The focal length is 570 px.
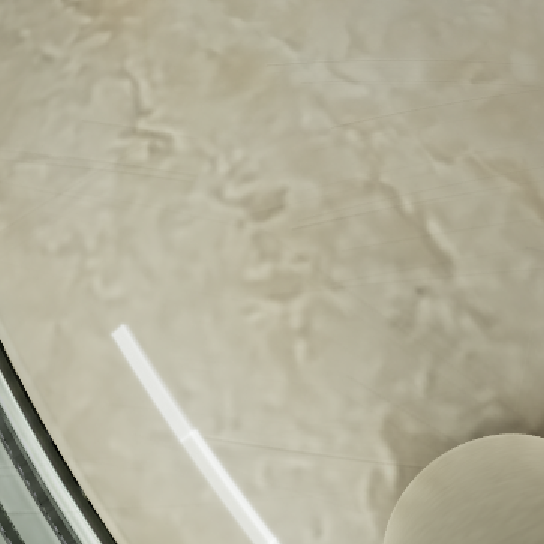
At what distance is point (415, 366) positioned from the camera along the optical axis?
0.217m

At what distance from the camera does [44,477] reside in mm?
242

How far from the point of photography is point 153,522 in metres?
0.227

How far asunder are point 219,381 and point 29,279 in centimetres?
11.2

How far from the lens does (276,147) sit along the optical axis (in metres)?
0.250

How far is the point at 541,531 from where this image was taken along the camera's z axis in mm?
70

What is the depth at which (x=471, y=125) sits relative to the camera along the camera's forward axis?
23.4cm

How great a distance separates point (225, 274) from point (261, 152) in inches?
2.24

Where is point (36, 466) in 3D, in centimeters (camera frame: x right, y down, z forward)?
(-11.4, 8.6, 24.3)

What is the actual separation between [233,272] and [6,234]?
126 mm

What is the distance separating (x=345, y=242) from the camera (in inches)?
9.22

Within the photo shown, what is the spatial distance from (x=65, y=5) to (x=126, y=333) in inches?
7.92

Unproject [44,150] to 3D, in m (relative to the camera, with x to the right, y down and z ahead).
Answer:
(-0.119, -0.065, 0.279)

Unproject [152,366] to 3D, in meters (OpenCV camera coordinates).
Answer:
(-0.052, 0.039, 0.241)

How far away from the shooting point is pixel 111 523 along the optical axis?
0.231 m

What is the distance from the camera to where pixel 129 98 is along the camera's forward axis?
0.897 ft
